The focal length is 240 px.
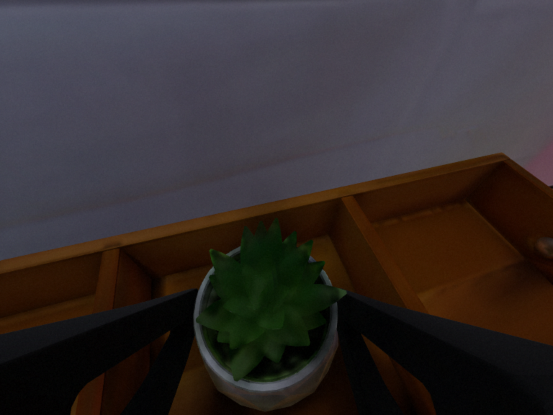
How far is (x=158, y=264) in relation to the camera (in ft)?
0.457

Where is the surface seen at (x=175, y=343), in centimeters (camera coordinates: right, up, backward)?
(-3.6, -4.8, -8.5)

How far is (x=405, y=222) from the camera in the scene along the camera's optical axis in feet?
0.599

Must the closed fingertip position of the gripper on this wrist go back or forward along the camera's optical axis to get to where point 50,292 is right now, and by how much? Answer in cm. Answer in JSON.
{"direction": "forward", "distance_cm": 2.7}

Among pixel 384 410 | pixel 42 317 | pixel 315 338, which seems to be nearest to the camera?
pixel 384 410

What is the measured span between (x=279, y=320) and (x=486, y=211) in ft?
0.650

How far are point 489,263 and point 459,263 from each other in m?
0.021

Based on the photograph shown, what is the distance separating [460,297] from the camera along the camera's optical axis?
5.81 inches

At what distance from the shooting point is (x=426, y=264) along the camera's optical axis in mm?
161

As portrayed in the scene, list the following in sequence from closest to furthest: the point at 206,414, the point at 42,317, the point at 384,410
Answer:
the point at 384,410 < the point at 206,414 < the point at 42,317

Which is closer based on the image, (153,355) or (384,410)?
(384,410)

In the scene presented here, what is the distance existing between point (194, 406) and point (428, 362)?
117 millimetres

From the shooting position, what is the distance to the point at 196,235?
0.129 m

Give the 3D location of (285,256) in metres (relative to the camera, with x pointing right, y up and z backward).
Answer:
(0.004, -0.020, -0.096)

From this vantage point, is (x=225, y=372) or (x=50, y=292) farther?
(x=50, y=292)

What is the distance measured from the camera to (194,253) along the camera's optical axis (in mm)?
141

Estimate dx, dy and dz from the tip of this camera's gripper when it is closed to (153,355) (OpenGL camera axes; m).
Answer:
(-0.060, -0.037, -0.022)

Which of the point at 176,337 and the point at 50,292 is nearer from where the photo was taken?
the point at 176,337

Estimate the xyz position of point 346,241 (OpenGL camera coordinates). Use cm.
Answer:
(4.3, -2.1, -14.6)

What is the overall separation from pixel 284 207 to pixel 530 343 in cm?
10.6

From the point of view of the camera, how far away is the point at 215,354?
8.4 cm

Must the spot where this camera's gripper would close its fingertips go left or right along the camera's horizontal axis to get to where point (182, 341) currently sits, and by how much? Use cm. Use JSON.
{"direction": "left", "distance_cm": 3.0}

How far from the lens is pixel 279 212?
0.135 metres

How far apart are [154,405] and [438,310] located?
0.151 m

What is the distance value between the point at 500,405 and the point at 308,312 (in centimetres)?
5.7

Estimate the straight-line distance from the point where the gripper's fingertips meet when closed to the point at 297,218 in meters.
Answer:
0.057

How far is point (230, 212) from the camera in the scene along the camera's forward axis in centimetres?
13.2
